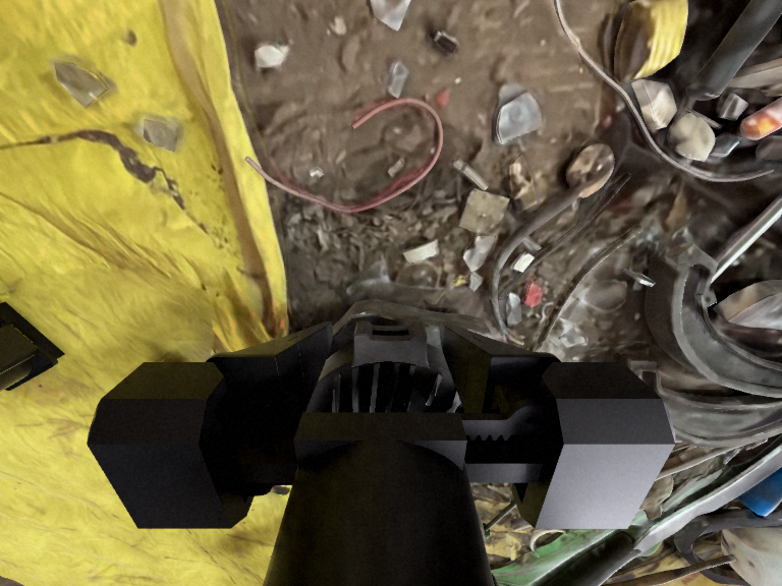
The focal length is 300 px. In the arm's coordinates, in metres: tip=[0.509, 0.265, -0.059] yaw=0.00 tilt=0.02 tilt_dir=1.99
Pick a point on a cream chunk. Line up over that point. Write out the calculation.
Cream chunk: pixel (694, 139)
Spot straight below the gripper: (386, 319)
Error right in the image: about 0.195 m
Error up in the image: about 0.109 m
Image right, in the arm's axes = (cos(yaw), sin(yaw)) = (cos(0.00), sin(0.00)) = (1.000, 0.000)
Image up, in the arm's axes = (-sin(yaw), cos(yaw)) = (0.000, 1.000)
Move = error right * image right + error up * image up = 0.195 * (1.000, 0.000) + 0.109 * (0.000, 1.000) = (0.195, 0.109) m
Target = tip + move = (0.509, 0.265) + (0.195, 0.109) = (0.704, 0.374) m
Length of the move = sqrt(0.195^2 + 0.109^2) = 0.223 m
Already lined up (within 0.02 m)? 0.223 >= 0.02, so no
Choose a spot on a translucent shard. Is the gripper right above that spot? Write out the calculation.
Translucent shard: pixel (92, 86)
Spot straight below the gripper: (386, 319)
Error right in the image: about -0.173 m
Error up in the image: about 0.134 m
Image right, in the arm's axes = (cos(yaw), sin(yaw)) = (cos(0.00), sin(0.00)) = (1.000, 0.000)
Image up, in the arm's axes = (-sin(yaw), cos(yaw)) = (0.000, 1.000)
Move = error right * image right + error up * image up = -0.173 * (1.000, 0.000) + 0.134 * (0.000, 1.000) = (-0.173, 0.134) m
Target = tip + move = (0.509, 0.265) + (-0.173, 0.134) = (0.336, 0.399) m
Length of the move = sqrt((-0.173)^2 + 0.134^2) = 0.219 m
Lined up (within 0.02 m)? 0.219 >= 0.02, so no
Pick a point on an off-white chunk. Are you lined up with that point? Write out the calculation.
Off-white chunk: pixel (657, 116)
Spot straight below the gripper: (386, 319)
Error right in the image: about 0.167 m
Error up in the image: about 0.121 m
Image right, in the arm's axes = (cos(yaw), sin(yaw)) = (cos(0.00), sin(0.00)) = (1.000, 0.000)
Image up, in the arm's axes = (-sin(yaw), cos(yaw)) = (0.000, 1.000)
Move = error right * image right + error up * image up = 0.167 * (1.000, 0.000) + 0.121 * (0.000, 1.000) = (0.167, 0.121) m
Target = tip + move = (0.509, 0.265) + (0.167, 0.121) = (0.676, 0.386) m
Length of the move = sqrt(0.167^2 + 0.121^2) = 0.206 m
Lined up (within 0.02 m)? 0.206 >= 0.02, so no
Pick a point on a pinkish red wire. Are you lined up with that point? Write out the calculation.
Pinkish red wire: pixel (428, 108)
Spot straight below the gripper: (386, 319)
Error right in the image: about 0.025 m
Error up in the image: about 0.125 m
Image right, in the arm's axes = (cos(yaw), sin(yaw)) = (cos(0.00), sin(0.00)) = (1.000, 0.000)
Image up, in the arm's axes = (-sin(yaw), cos(yaw)) = (0.000, 1.000)
Move = error right * image right + error up * image up = 0.025 * (1.000, 0.000) + 0.125 * (0.000, 1.000) = (0.025, 0.125) m
Target = tip + move = (0.509, 0.265) + (0.025, 0.125) = (0.534, 0.390) m
Length of the move = sqrt(0.025^2 + 0.125^2) = 0.127 m
Lined up (within 0.02 m)? 0.127 >= 0.02, so no
